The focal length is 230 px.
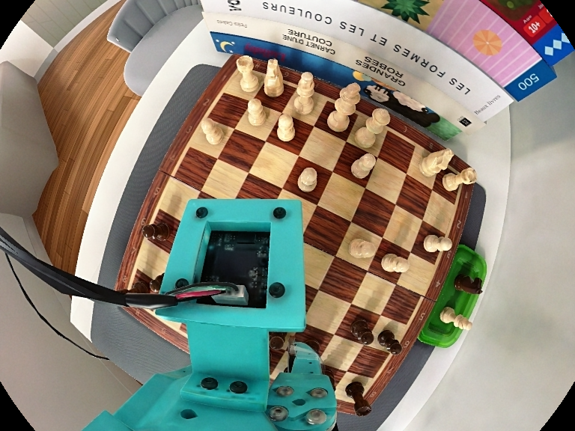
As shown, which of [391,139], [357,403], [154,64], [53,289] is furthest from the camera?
[53,289]

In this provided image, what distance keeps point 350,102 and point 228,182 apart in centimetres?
11.1

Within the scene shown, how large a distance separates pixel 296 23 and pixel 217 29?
0.10 meters

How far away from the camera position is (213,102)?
0.610 ft

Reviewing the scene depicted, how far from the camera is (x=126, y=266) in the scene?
175mm

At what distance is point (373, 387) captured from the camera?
0.541 feet

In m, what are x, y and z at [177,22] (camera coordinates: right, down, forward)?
(-0.411, -0.717, 0.565)

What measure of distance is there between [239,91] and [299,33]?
0.08 metres

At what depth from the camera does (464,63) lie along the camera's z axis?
10.9 cm

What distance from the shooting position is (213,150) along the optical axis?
182 millimetres

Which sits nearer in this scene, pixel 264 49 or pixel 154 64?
pixel 264 49

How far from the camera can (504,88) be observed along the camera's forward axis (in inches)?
4.11

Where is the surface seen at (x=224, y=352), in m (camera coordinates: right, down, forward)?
(-0.017, 0.038, 0.054)

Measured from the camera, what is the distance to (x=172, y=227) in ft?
0.58

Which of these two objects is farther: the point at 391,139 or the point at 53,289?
the point at 53,289

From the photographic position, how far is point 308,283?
0.570ft

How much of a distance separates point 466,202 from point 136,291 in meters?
0.32
